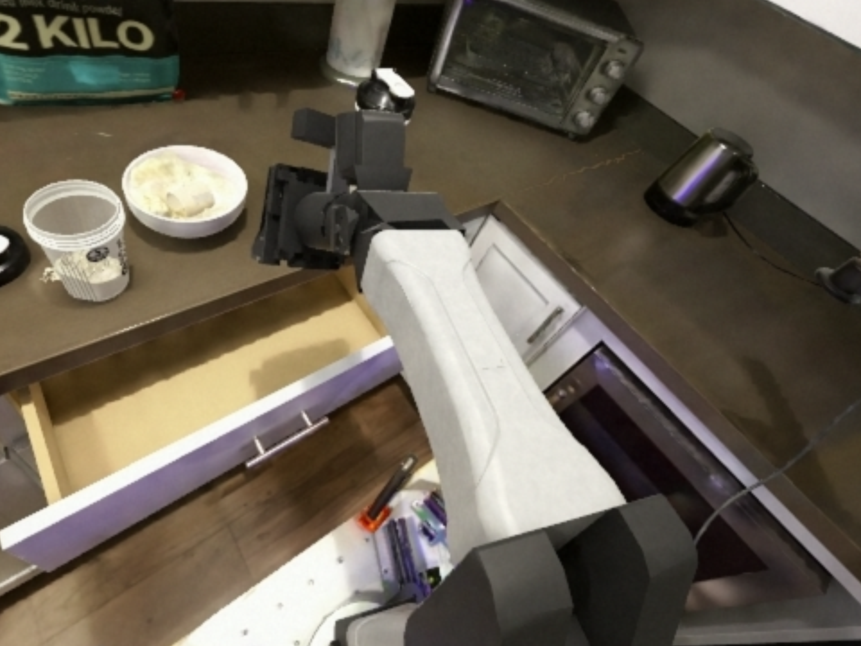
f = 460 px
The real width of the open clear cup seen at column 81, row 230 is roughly 9.6 centimetres.
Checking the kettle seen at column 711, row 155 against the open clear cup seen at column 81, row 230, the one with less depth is the open clear cup.
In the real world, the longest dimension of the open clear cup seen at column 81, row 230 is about 14.7 centimetres.
